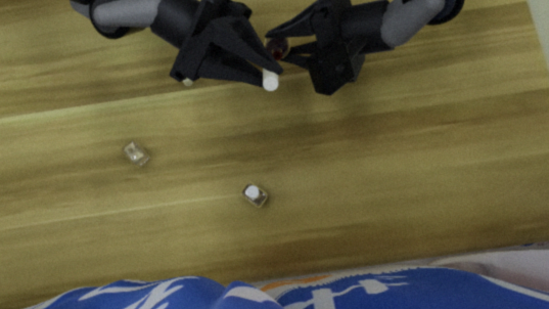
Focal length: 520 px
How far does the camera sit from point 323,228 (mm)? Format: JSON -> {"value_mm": 759}
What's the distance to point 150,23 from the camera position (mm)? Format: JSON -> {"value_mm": 532}
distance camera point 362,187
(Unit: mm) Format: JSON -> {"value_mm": 768}
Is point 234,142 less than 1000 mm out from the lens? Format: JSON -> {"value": true}
